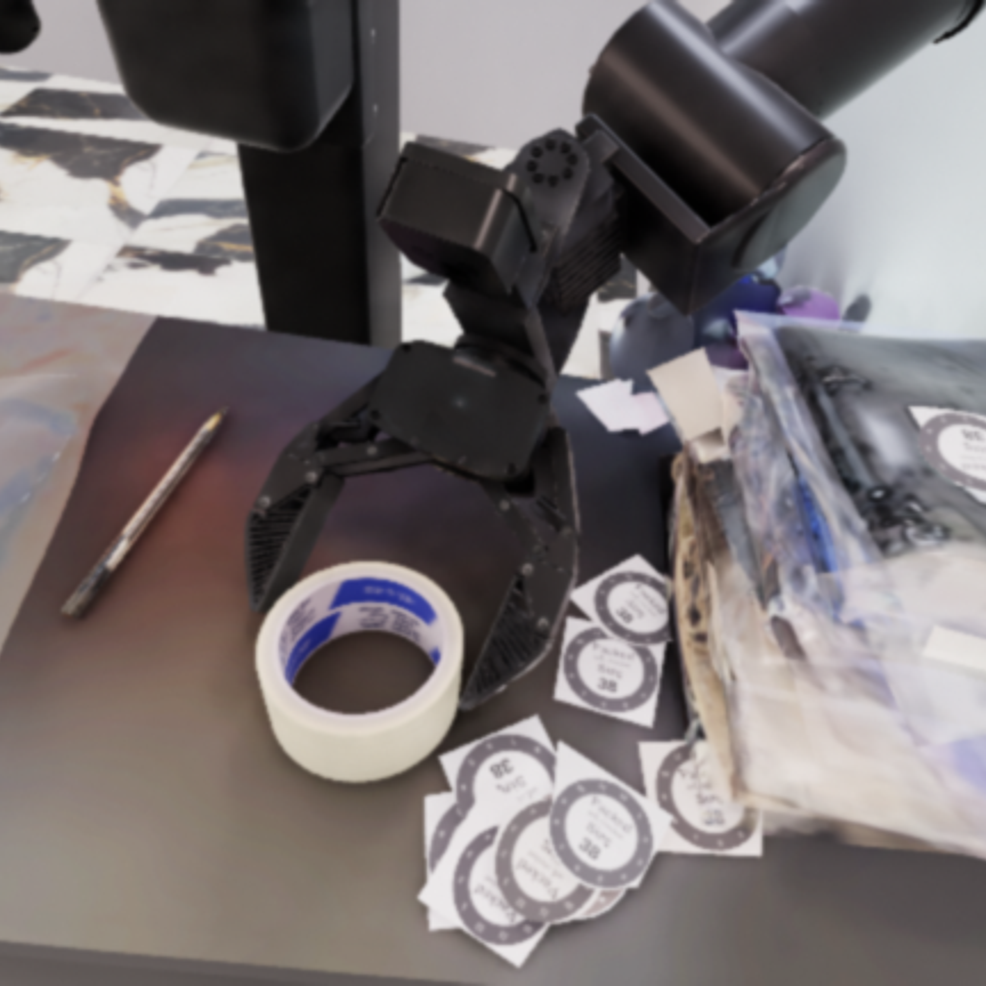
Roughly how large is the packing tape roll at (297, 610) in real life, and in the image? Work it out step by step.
True size ≈ 10.1 cm
Opposite edges: (359, 561), (359, 780)
Size in the image = 780 − 561 = 219 px
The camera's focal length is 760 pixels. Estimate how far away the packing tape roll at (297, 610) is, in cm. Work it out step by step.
Distance from the camera = focal length × true size ÷ size in the image = 760 × 10.1 ÷ 219 = 35.1 cm
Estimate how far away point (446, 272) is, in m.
0.292
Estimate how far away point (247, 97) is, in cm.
64.5
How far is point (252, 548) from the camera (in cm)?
35.3
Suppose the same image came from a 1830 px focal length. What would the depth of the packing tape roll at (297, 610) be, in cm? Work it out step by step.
Distance from the camera = focal length × true size ÷ size in the image = 1830 × 10.1 ÷ 219 = 84.4 cm
